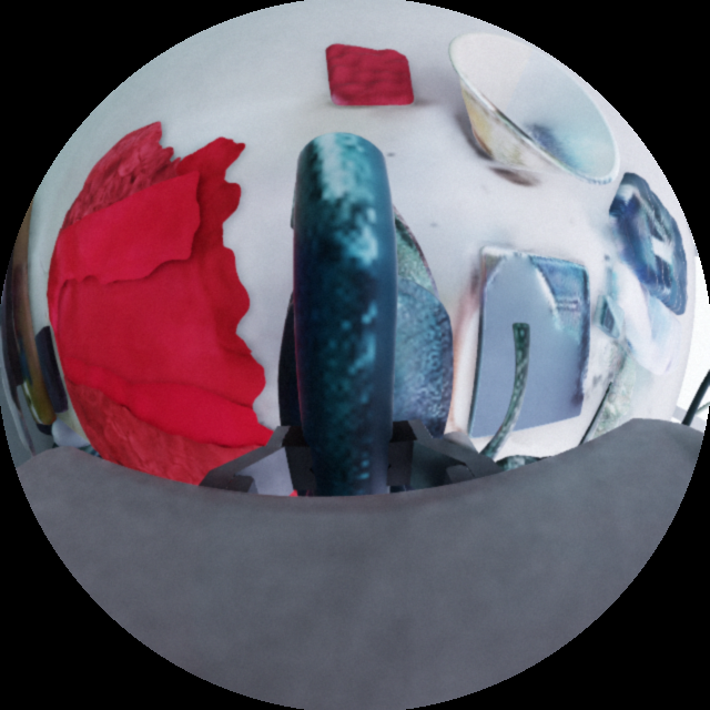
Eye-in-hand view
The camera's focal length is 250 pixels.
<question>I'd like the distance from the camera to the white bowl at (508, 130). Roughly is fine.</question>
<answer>About 10 cm.</answer>
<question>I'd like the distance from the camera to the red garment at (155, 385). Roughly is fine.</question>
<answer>About 24 cm.</answer>
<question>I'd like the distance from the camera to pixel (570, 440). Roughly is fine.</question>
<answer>About 27 cm.</answer>
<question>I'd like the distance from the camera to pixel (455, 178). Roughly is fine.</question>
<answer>About 19 cm.</answer>
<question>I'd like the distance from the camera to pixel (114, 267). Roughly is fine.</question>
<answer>About 20 cm.</answer>
